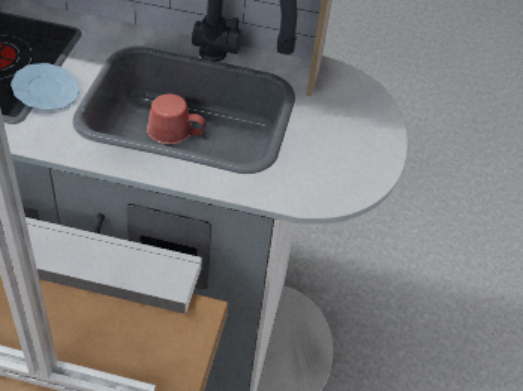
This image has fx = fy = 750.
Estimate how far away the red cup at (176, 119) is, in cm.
92.7
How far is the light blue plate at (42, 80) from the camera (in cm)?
86.0
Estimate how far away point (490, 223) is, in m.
1.564
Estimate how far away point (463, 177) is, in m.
1.652
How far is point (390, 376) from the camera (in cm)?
130.2
